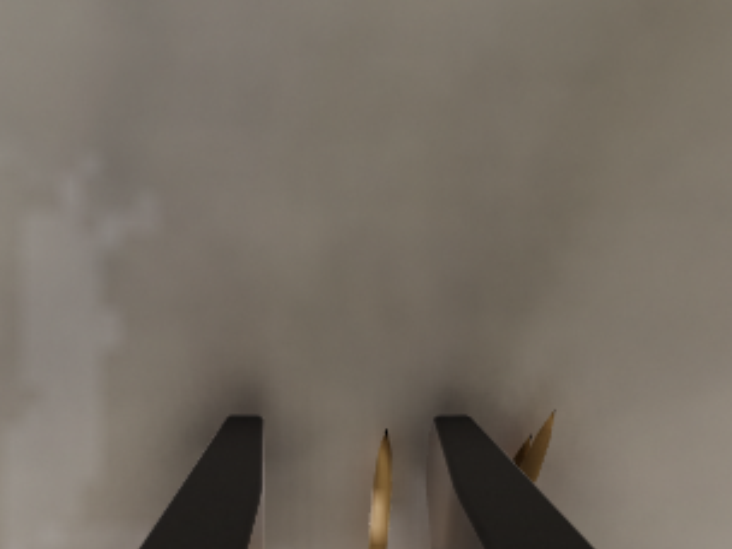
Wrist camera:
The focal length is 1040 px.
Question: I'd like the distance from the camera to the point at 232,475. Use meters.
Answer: 0.100 metres, roughly.

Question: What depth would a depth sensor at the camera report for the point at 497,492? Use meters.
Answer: That's 0.100 metres.

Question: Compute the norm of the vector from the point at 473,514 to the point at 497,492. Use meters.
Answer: They're about 0.004 metres apart.

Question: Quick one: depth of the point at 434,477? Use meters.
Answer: It's roughly 0.113 metres from the lens.

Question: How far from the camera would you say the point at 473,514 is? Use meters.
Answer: I'd say 0.097 metres.

